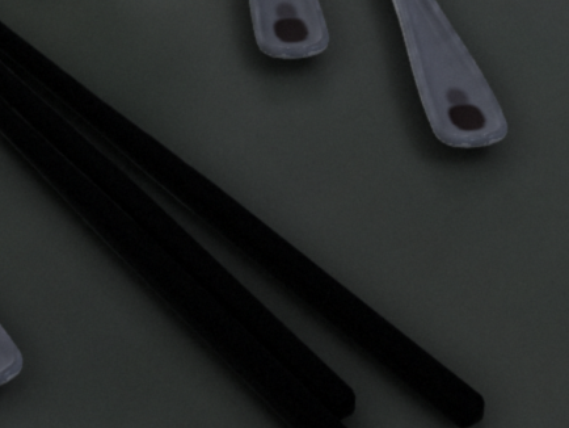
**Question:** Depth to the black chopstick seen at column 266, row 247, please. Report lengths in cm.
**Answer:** 61.5 centimetres.

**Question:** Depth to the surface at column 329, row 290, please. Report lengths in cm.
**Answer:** 60.4 centimetres.

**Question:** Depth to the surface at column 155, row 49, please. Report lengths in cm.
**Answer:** 68.4 centimetres.

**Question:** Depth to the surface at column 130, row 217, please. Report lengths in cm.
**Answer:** 62.4 centimetres.

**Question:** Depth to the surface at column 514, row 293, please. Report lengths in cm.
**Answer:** 61.4 centimetres.

